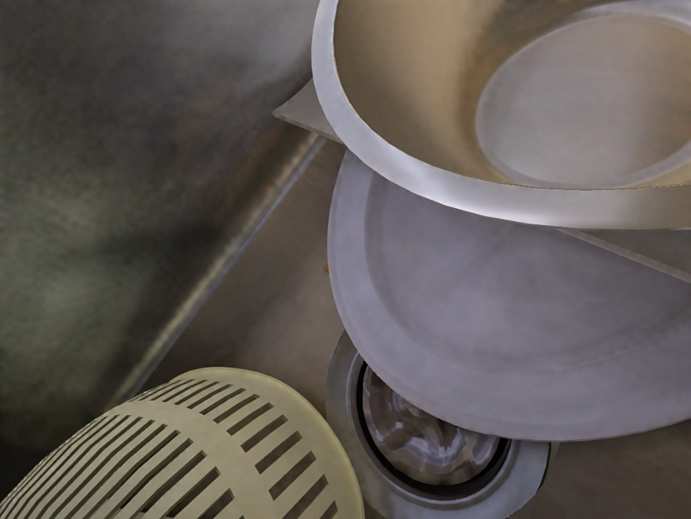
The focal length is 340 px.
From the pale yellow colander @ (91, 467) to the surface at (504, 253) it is 0.182 m.
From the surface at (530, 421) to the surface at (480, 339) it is 0.034 m.
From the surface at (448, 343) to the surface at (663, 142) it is 0.101 m.
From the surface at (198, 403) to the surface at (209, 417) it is 0.017 m.
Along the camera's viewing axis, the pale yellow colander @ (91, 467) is 0.115 m out.
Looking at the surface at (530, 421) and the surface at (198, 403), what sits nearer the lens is the surface at (530, 421).
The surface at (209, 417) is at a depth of 0.134 m.
